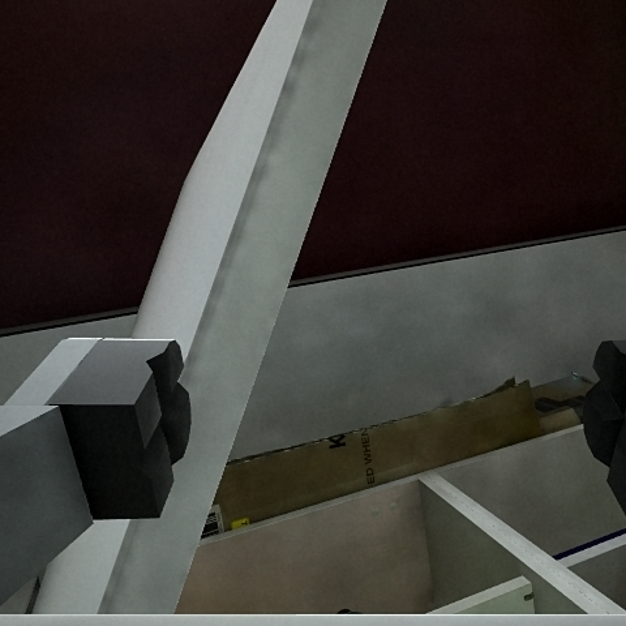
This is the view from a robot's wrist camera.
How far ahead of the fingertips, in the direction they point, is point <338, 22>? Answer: ~86mm
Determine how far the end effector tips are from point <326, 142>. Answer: ~82mm
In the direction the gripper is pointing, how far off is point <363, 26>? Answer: ~93mm
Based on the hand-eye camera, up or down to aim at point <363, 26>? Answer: Up
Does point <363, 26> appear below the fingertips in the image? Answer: No
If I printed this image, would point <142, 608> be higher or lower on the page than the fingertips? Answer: Lower
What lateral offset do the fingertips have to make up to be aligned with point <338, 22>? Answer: Left: 9mm
